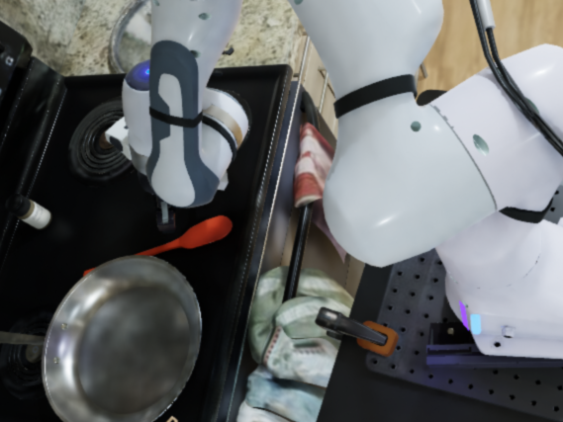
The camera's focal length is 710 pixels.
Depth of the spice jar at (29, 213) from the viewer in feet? 4.6
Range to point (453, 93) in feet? 2.0
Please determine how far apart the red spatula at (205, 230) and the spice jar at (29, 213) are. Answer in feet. 1.2
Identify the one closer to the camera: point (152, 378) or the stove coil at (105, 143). point (152, 378)
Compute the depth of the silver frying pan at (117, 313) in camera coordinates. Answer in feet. 4.2
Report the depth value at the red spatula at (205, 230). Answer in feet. 4.3
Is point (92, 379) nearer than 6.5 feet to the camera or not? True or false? true
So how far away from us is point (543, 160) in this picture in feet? 1.9
